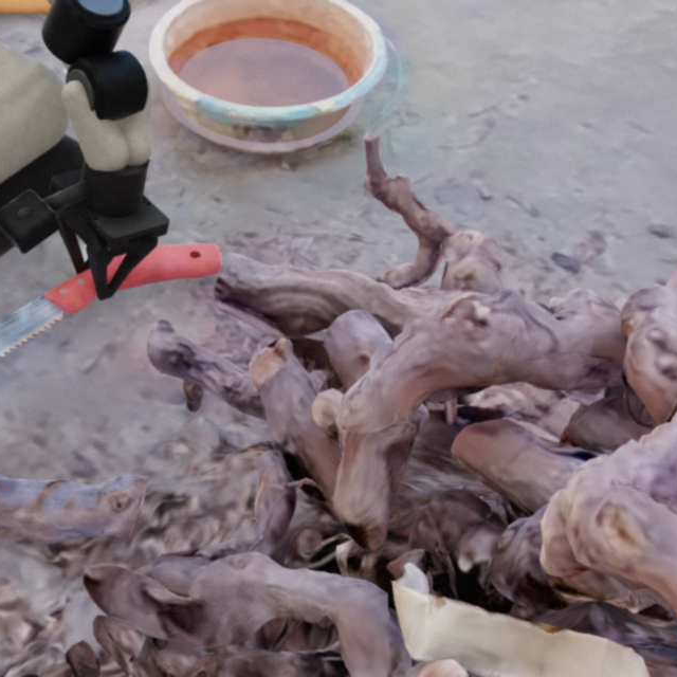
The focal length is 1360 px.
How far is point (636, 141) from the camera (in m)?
1.500
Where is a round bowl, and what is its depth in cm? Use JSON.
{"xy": [255, 51], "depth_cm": 155.3}
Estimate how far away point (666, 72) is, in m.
1.593
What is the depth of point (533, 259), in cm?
135.5
